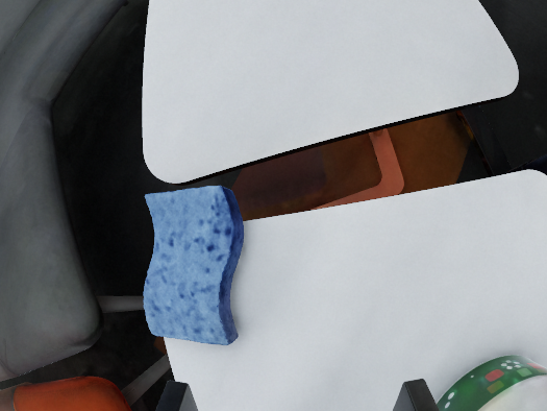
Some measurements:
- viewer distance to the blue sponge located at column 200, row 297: 18.7cm
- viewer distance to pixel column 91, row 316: 48.6cm
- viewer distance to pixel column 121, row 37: 110.9cm
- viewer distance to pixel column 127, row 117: 101.8cm
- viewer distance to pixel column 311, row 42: 21.6cm
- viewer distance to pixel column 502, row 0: 74.8cm
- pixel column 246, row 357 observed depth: 19.8cm
